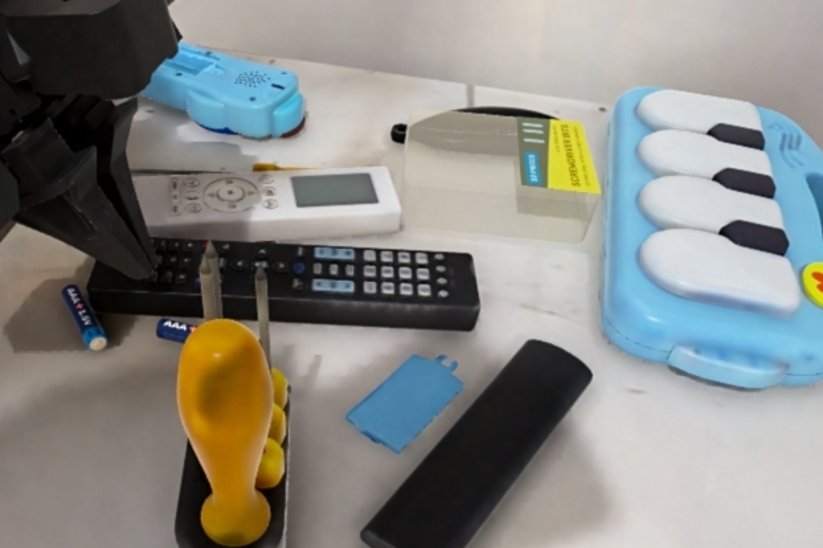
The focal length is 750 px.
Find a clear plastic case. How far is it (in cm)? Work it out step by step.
Pixel: (443, 168)
Endpoints: (381, 162), (600, 184)
Apparent size = √((600 − 381)² + (184 − 162)²) = 220 px
True size ≈ 14.7 cm
Depth = focal length × true size ÷ apparent size = 750 × 14.7 ÷ 220 = 50.1 cm
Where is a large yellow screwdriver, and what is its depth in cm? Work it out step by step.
Pixel: (222, 393)
Endpoints: (186, 432), (268, 432)
Apparent size = 268 − 186 = 82 px
True size ≈ 2.5 cm
Depth = focal length × true size ÷ apparent size = 750 × 2.5 ÷ 82 = 22.9 cm
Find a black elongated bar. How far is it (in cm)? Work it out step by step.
Pixel: (447, 477)
Endpoints: (447, 432), (514, 482)
Apparent size = √((514 − 447)² + (482 − 432)²) = 84 px
True size ≈ 3.9 cm
Depth = focal length × true size ÷ apparent size = 750 × 3.9 ÷ 84 = 34.8 cm
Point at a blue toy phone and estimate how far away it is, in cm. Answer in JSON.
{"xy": [228, 88], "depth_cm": 53.0}
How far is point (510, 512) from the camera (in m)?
0.342
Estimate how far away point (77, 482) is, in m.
0.344
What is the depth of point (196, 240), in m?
0.432
